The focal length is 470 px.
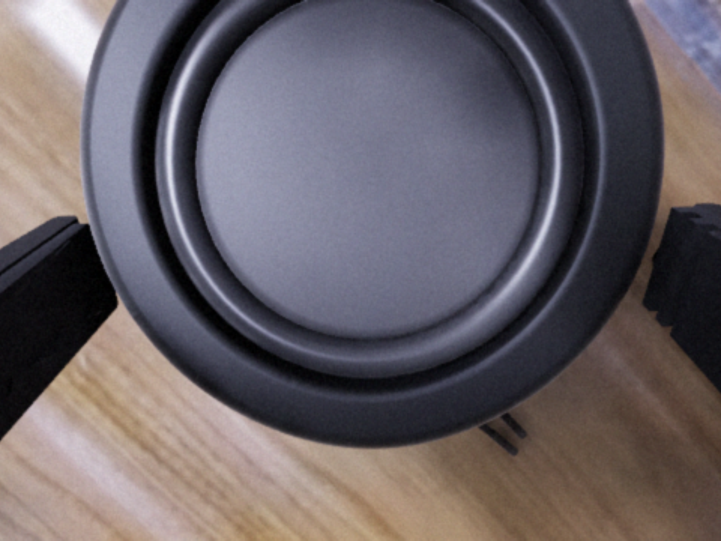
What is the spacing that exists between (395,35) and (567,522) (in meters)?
0.19

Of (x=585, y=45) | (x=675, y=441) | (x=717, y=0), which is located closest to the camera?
(x=585, y=45)

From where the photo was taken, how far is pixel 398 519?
17.9 cm

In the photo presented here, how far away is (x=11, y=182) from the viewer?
0.17 meters

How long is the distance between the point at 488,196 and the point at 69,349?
5.9 centimetres

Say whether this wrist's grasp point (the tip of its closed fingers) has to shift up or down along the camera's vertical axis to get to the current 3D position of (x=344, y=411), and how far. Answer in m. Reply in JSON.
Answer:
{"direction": "down", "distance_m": 0.021}

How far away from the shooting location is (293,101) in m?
0.06

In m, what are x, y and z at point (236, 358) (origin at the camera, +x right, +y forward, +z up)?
(-0.017, 0.063, -0.012)

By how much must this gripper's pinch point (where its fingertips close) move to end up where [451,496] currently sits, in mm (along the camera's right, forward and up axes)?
(32, 106, -87)

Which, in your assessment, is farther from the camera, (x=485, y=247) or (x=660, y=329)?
(x=660, y=329)

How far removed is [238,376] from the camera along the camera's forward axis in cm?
6.4

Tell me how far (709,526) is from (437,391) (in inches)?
7.16

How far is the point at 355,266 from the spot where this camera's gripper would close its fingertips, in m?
0.009

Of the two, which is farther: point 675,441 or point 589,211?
point 675,441

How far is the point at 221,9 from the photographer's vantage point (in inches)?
2.26

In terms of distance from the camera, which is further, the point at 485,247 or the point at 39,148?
the point at 39,148

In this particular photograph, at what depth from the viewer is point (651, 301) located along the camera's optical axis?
0.07 m

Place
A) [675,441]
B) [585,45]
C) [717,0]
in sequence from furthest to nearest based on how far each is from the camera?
1. [675,441]
2. [717,0]
3. [585,45]

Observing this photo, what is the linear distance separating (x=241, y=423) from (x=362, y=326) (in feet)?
0.43

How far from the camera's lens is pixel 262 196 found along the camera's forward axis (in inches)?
2.41

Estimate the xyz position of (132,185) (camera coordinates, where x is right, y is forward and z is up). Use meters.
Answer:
(-0.029, 0.060, 0.011)

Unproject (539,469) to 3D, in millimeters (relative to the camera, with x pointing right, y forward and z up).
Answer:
(67, 173, -74)

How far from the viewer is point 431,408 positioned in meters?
0.06

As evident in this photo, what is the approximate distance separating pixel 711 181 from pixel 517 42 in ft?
0.46

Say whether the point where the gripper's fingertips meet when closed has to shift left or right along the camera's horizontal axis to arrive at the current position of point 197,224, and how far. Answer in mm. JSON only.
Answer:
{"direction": "left", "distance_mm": 24}

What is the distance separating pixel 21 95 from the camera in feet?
0.53
